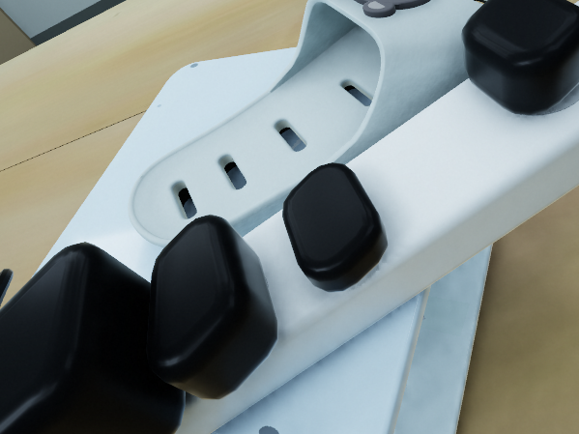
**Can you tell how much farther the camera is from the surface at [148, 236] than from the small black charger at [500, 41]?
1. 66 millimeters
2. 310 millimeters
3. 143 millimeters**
1

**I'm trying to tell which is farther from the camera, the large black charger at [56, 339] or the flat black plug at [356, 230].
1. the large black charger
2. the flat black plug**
2

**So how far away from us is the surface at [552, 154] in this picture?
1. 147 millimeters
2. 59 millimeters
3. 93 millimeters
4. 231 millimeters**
1

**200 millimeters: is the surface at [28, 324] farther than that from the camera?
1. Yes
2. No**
2

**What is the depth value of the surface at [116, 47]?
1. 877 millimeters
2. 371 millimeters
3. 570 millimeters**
1

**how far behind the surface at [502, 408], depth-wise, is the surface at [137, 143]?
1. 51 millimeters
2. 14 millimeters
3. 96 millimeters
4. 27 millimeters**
1

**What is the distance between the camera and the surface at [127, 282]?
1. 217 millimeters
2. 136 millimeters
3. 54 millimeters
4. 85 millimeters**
2

